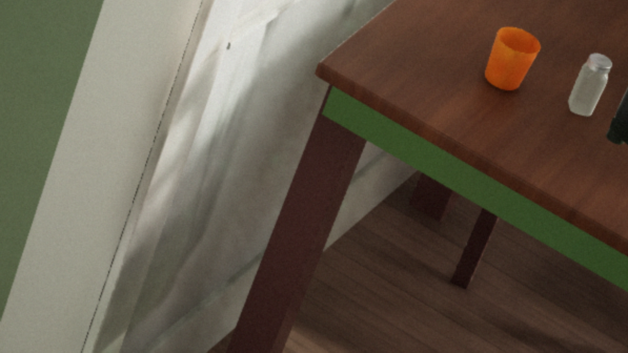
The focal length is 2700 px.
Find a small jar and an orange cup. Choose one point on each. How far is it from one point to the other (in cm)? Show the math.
Small jar: pixel (578, 101), depth ≈ 452.8 cm
Orange cup: pixel (517, 61), depth ≈ 448.7 cm
Offset in the image plane ≈ 12.2 cm
Depth offset = 452.8 - 448.7 = 4.1 cm
Distance = √(offset in the image plane² + depth offset²) = √(12.2² + 4.1²) = 12.9 cm
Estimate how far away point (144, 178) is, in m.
4.136
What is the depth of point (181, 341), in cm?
471.4
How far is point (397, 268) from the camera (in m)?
5.318
